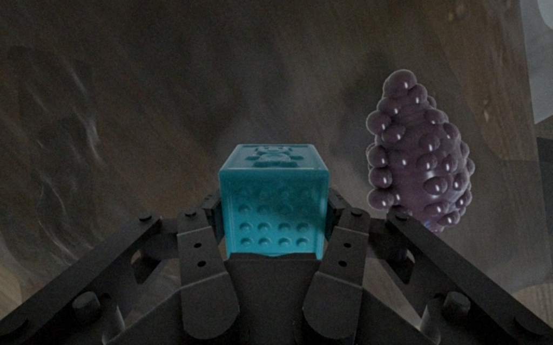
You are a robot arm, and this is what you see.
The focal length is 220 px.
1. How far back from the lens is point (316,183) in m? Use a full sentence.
The estimated depth of point (316,183) from the camera is 0.107 metres.
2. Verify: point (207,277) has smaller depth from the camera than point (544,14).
yes
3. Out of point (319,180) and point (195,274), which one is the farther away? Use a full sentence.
Between point (319,180) and point (195,274), the one lying at greater depth is point (319,180).
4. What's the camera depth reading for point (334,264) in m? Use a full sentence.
In camera coordinates, point (334,264) has a depth of 0.065 metres.
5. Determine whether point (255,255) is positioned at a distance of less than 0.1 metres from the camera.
yes
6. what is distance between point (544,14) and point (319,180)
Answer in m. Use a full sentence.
The distance separating point (544,14) and point (319,180) is roughly 0.927 metres.
